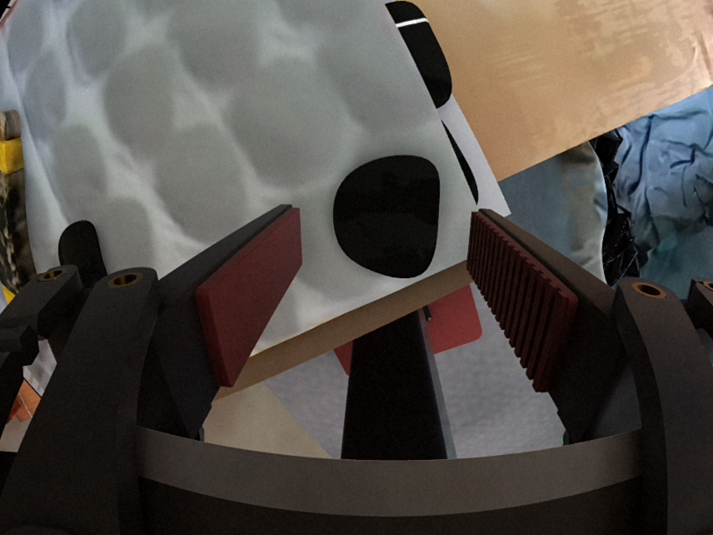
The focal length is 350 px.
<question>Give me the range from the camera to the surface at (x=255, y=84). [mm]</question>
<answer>134mm</answer>
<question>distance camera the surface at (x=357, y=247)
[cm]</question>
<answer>15.4cm</answer>
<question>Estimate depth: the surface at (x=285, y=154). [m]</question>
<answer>0.144m</answer>
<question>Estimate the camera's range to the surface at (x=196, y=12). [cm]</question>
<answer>12.0cm</answer>
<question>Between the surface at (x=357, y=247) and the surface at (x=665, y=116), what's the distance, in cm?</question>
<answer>71.5cm</answer>
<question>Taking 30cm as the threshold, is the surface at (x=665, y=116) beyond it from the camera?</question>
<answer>yes</answer>
